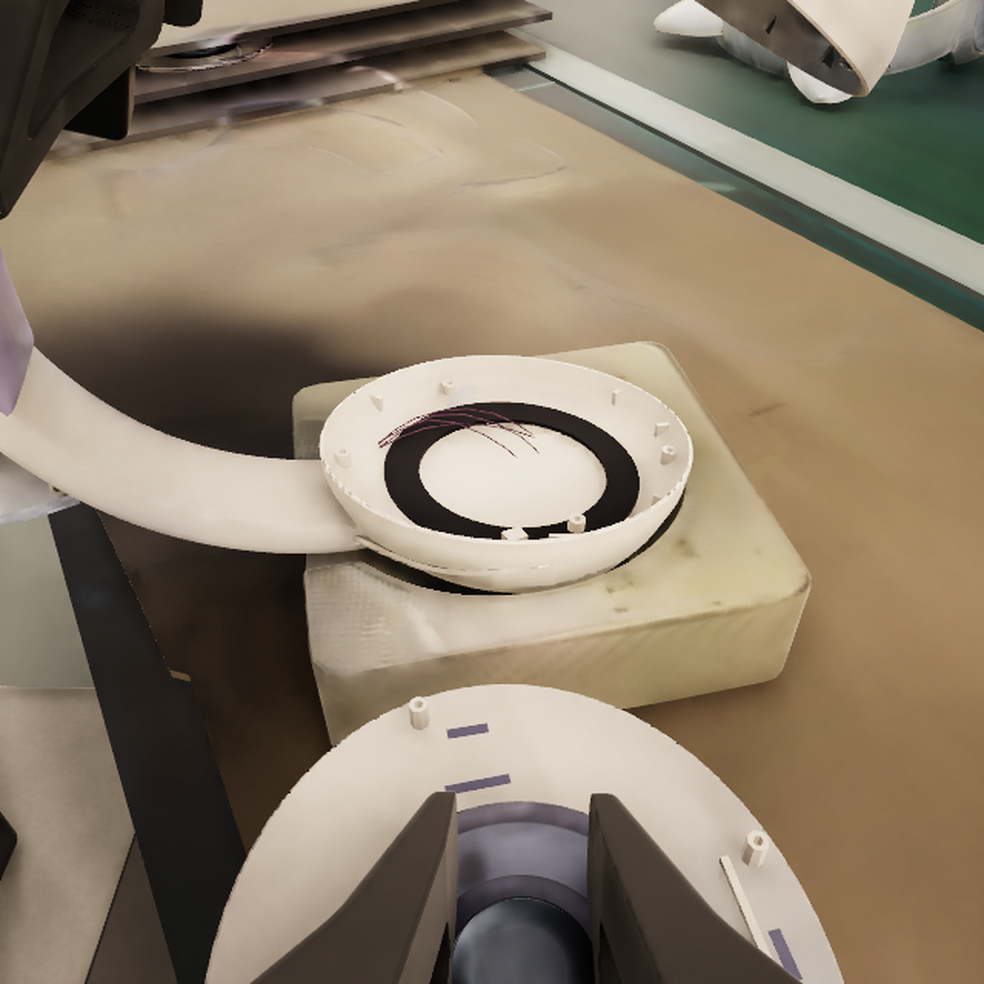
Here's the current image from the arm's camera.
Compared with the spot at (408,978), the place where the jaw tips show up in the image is higher.
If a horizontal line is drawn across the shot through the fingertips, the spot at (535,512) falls above it.
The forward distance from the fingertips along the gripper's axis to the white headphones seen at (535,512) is 11.3 cm.
